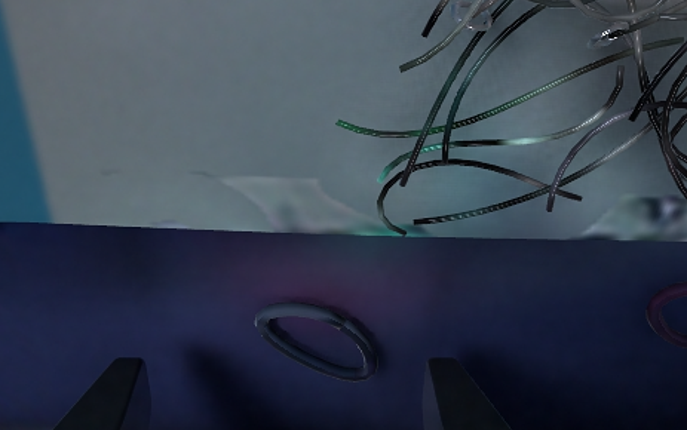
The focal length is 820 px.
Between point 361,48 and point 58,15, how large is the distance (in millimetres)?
34

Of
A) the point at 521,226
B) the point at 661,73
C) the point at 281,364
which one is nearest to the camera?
the point at 661,73

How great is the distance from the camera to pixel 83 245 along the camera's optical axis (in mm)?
117

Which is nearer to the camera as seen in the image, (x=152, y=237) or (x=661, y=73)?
(x=661, y=73)

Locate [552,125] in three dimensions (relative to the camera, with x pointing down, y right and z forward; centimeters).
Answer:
(-1.1, 2.5, 10.0)

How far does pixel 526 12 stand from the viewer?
0.086m

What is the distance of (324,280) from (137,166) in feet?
0.108

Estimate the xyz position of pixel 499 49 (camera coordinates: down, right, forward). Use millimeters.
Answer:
(-19, 18, 93)

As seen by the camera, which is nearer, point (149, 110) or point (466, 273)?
point (149, 110)

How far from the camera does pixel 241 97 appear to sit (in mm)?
97

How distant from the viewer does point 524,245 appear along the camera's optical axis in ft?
0.383

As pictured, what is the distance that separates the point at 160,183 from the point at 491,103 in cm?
4.3

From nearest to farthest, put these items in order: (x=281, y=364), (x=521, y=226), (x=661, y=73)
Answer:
(x=661, y=73) < (x=521, y=226) < (x=281, y=364)

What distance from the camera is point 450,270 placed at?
120 mm

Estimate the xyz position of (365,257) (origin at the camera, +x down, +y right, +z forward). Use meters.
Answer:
(0.006, 0.003, 0.118)

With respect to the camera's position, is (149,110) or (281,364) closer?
(149,110)

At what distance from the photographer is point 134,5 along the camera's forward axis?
0.090 m

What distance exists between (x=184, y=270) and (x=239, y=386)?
0.090ft

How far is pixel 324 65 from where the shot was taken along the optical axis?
9.5 cm

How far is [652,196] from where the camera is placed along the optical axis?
4.21 inches

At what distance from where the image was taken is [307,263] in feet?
0.389

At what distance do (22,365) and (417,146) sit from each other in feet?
0.266
